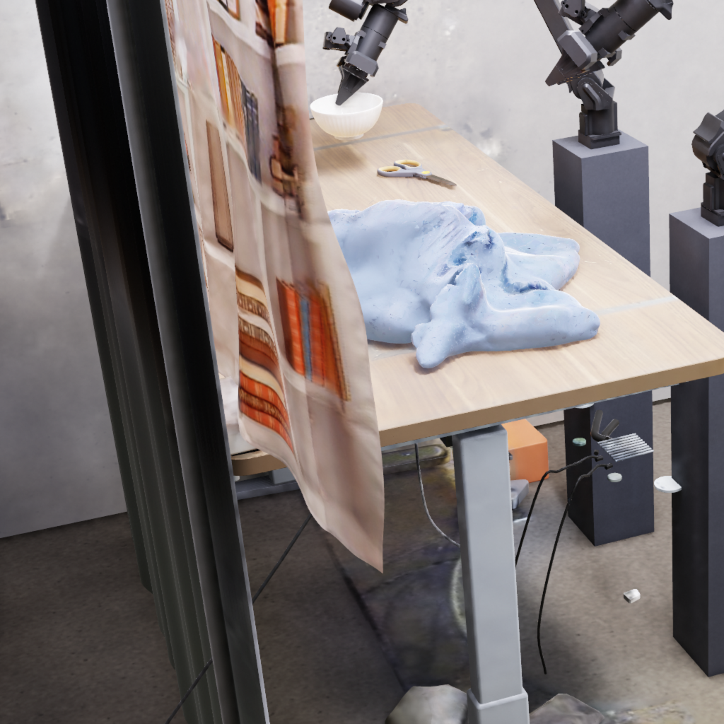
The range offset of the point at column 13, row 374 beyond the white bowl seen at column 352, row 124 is 0.50 m.
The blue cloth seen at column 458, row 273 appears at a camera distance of 2.20 m.
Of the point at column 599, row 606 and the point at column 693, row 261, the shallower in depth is the point at column 693, row 261.
